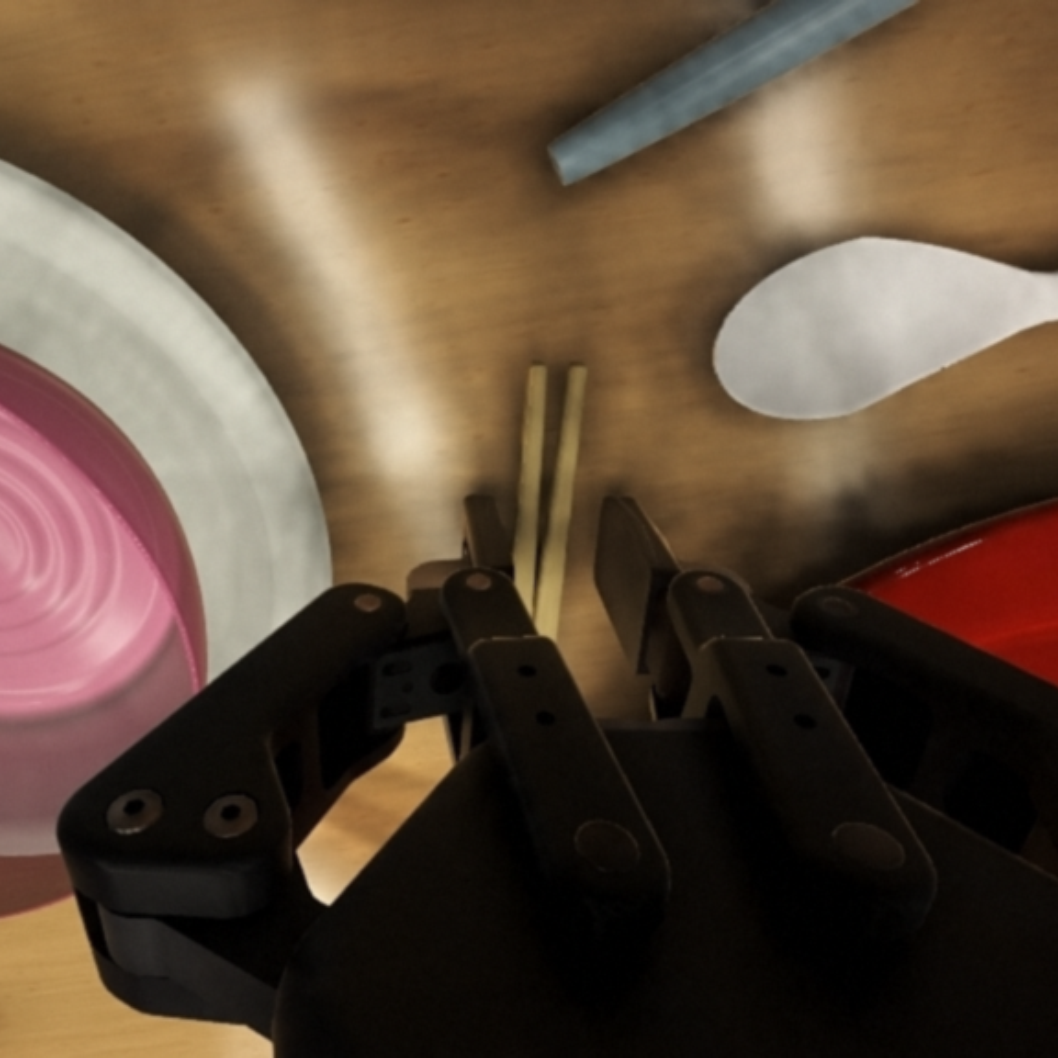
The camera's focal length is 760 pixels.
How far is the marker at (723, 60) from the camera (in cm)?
11.5
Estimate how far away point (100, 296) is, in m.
0.127
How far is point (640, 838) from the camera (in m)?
0.072
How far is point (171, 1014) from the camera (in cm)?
8.4
